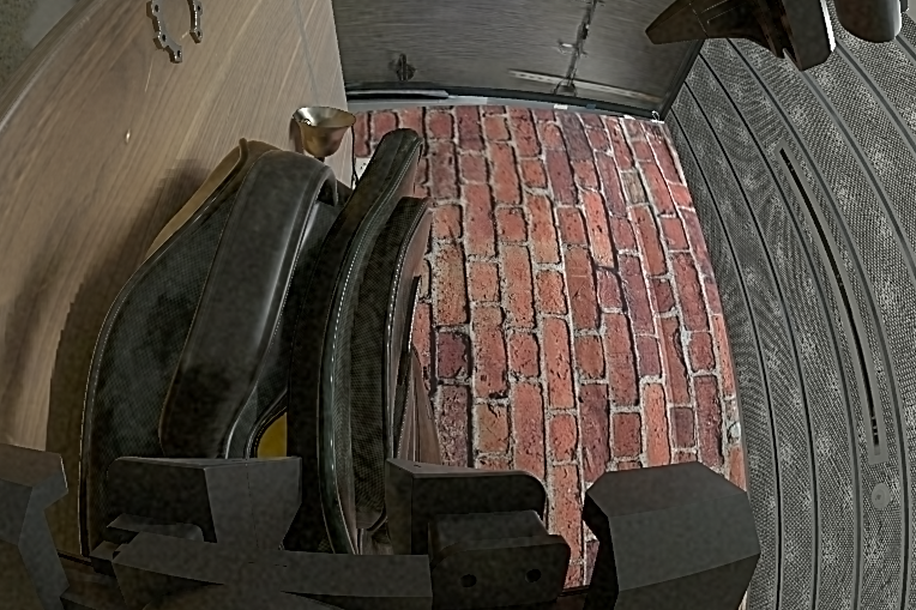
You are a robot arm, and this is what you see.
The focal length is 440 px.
Operator: Do you need to move left to be aligned with the notched open ring?
Robot: Yep.
Operator: What is the remaining forward travel for the fingers to reach the metal hand bell in cm?
Robot: 31.2
Operator: How far above or below the gripper's pointing line does the metal hand bell sit in the in-hand camera in cm?
Robot: up 24.2
Operator: Suppose you drive the end effector forward by 10 centimetres. Would you still come up short of the spot at pixel (x=399, y=282)?
Robot: Nope.
Operator: Estimate the sideways and vertical offset of the spot at pixel (x=399, y=282) from the gripper's line of sight. Report lengths in cm.
Robot: right 2.0, up 6.8
Operator: How far away does the notched open ring sit from the point where this was shot in cm?
Robot: 15.8
Operator: How far to the side of the end effector does the metal hand bell lie in cm?
Robot: left 5.8
Operator: Measure the sideways offset of the spot at pixel (x=390, y=149) from the jaws. Report lengths in cm.
Robot: right 1.4
